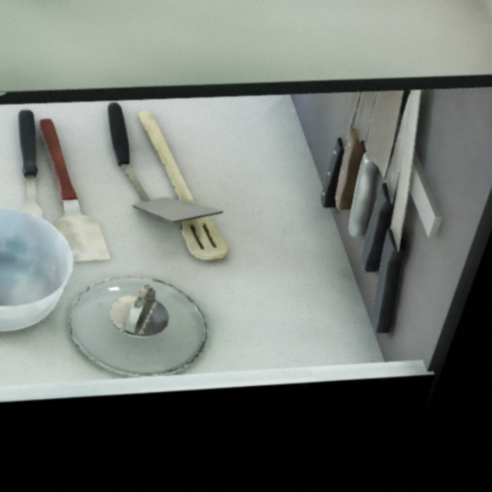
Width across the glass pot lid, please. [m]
about 0.17 m
